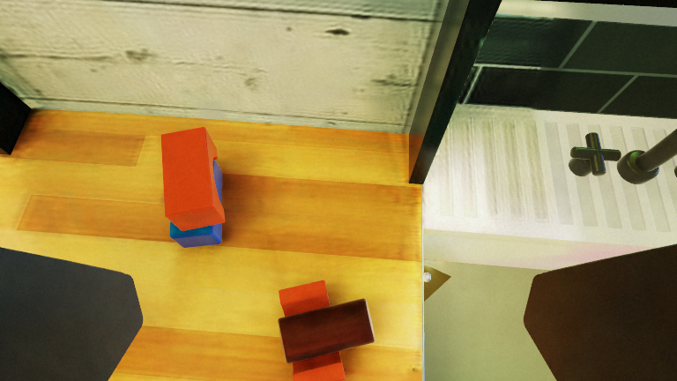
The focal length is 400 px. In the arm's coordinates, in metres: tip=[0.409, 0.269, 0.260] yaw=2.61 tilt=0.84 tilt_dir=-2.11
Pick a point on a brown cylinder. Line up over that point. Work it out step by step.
Brown cylinder: pixel (341, 322)
Spot straight below the gripper: (336, 342)
Error right in the picture ≈ 0.003 m
Error up in the picture ≈ 0.011 m
Picture right, in the arm's axes = (cos(yaw), sin(yaw)) = (cos(2.61), sin(2.61)) = (-0.862, 0.507)
Picture up, in the arm's axes = (-sin(yaw), cos(yaw)) = (-0.507, -0.862)
Move = error right × picture right + error up × picture up = 0.003 × (-0.862, 0.507) + 0.011 × (-0.507, -0.862) = (-0.008, -0.008) m
New position = tip + move = (0.409, 0.269) + (-0.008, -0.008) = (0.401, 0.261) m
Distance to move = √((-0.008)² + (-0.008)²) = 0.011 m
Lined up already (within 0.02 m)? 0.011 < 0.02, so yes
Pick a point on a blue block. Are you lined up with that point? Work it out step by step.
Blue block: pixel (185, 241)
Spot straight below the gripper: (336, 342)
Error right in the picture ≈ -0.106 m
Error up in the picture ≈ 0.068 m
Picture right, in the arm's axes = (cos(yaw), sin(yaw)) = (cos(2.61), sin(2.61)) = (-0.862, 0.507)
Picture up, in the arm's axes = (-sin(yaw), cos(yaw)) = (-0.507, -0.862)
Move = error right × picture right + error up × picture up = -0.106 × (-0.862, 0.507) + 0.068 × (-0.507, -0.862) = (0.057, -0.112) m
New position = tip + move = (0.409, 0.269) + (0.057, -0.112) = (0.466, 0.157) m
Distance to move = √(0.057² + (-0.112)²) = 0.126 m
Lined up (within 0.02 m)? 0.126 ≥ 0.02, so no
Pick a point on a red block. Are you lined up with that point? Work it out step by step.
Red block: pixel (186, 151)
Spot straight below the gripper: (336, 342)
Error right in the picture ≈ -0.098 m
Error up in the picture ≈ 0.116 m
Picture right, in the arm's axes = (cos(yaw), sin(yaw)) = (cos(2.61), sin(2.61)) = (-0.862, 0.507)
Picture up, in the arm's axes = (-sin(yaw), cos(yaw)) = (-0.507, -0.862)
Move = error right × picture right + error up × picture up = -0.098 × (-0.862, 0.507) + 0.116 × (-0.507, -0.862) = (0.026, -0.150) m
New position = tip + move = (0.409, 0.269) + (0.026, -0.150) = (0.435, 0.119) m
Distance to move = √(0.026² + (-0.150)²) = 0.152 m
Lined up (within 0.02 m)? 0.152 ≥ 0.02, so no
